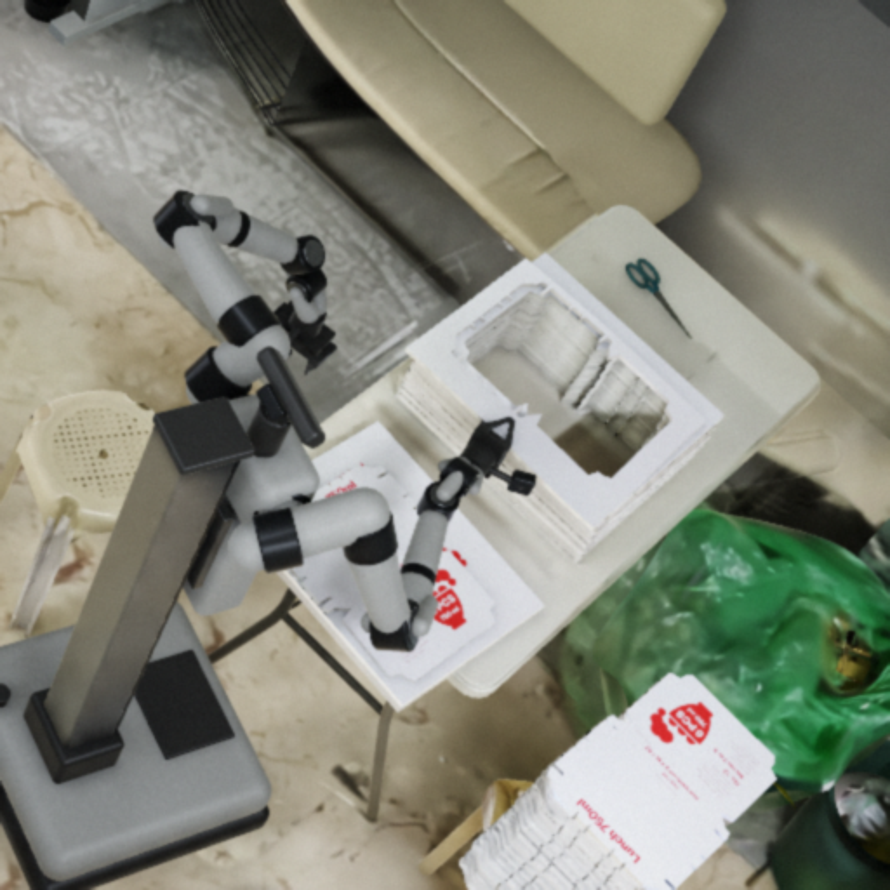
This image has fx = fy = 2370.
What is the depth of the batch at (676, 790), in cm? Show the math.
True size ≈ 28.7 cm
Edge pixels: (605, 719), (725, 839)
Apparent size = √((725 - 605)² + (839 - 719)²) = 170 px
Depth = focal length · true size / apparent size = 2370 · 28.7 / 170 = 400.1 cm
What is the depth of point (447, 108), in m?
5.389
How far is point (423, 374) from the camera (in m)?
4.384
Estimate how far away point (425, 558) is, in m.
4.001
